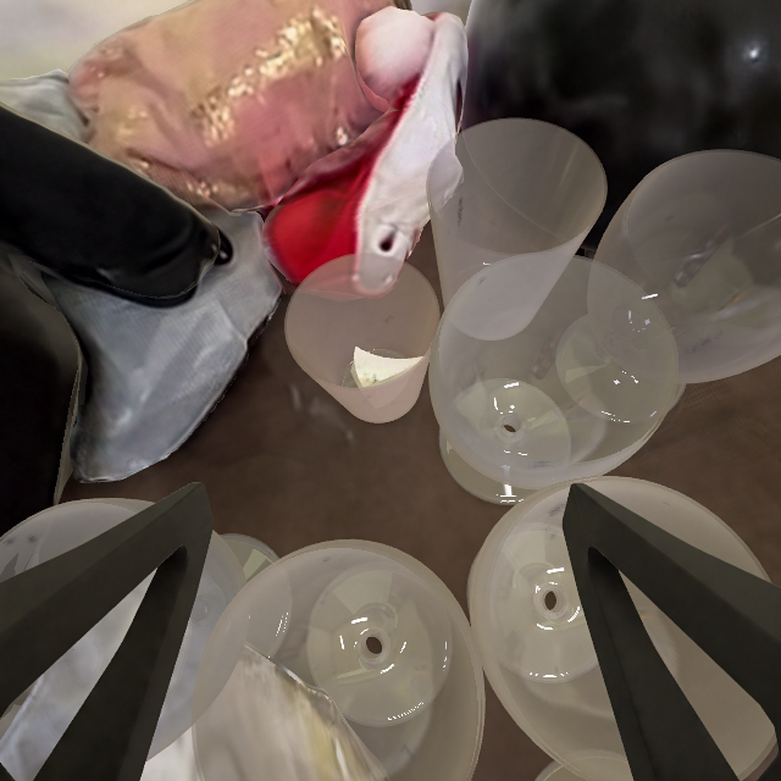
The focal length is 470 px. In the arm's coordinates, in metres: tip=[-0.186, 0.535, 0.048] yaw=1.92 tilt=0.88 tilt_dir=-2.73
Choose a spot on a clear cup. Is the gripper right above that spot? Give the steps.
Clear cup: pixel (332, 314)
Going straight down, the gripper lands at: (409, 536)
Error right in the picture ≈ -0.033 m
Error up in the picture ≈ 0.099 m
Picture right, in the arm's axes = (cos(yaw), sin(yaw)) = (cos(1.92), sin(1.92)) = (-0.342, 0.940)
Picture up, in the arm's axes = (-sin(yaw), cos(yaw)) = (-0.940, -0.342)
Move = error right × picture right + error up × picture up = -0.033 × (-0.342, 0.940) + 0.099 × (-0.940, -0.342) = (-0.082, -0.065) m
Goal = tip + move = (-0.186, 0.535) + (-0.082, -0.065) = (-0.268, 0.470) m
Distance to move = √((-0.082)² + (-0.065)²) = 0.105 m
Lined up (within 0.02 m)? 0.105 ≥ 0.02, so no
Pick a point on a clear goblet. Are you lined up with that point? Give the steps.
Clear goblet: pixel (508, 323)
Going straight down, the gripper lands at: (409, 536)
Error right in the picture ≈ 0.046 m
Error up in the picture ≈ 0.081 m
Picture right, in the arm's axes = (cos(yaw), sin(yaw)) = (cos(1.92), sin(1.92)) = (-0.342, 0.940)
Picture up, in the arm's axes = (-sin(yaw), cos(yaw)) = (-0.940, -0.342)
Move = error right × picture right + error up × picture up = 0.046 × (-0.342, 0.940) + 0.081 × (-0.940, -0.342) = (-0.092, 0.016) m
Goal = tip + move = (-0.186, 0.535) + (-0.092, 0.016) = (-0.278, 0.551) m
Distance to move = √((-0.092)² + 0.016²) = 0.093 m
Lined up (within 0.02 m)? 0.093 ≥ 0.02, so no
